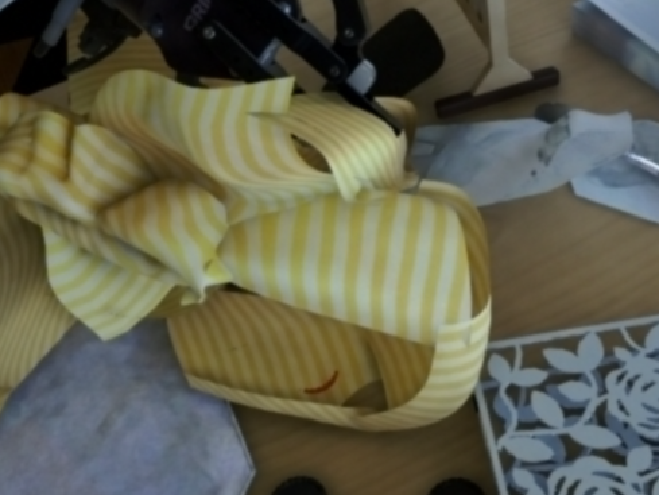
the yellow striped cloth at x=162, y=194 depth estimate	392 millimetres
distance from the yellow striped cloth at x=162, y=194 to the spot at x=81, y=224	41 millimetres
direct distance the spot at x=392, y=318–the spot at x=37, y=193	170 millimetres
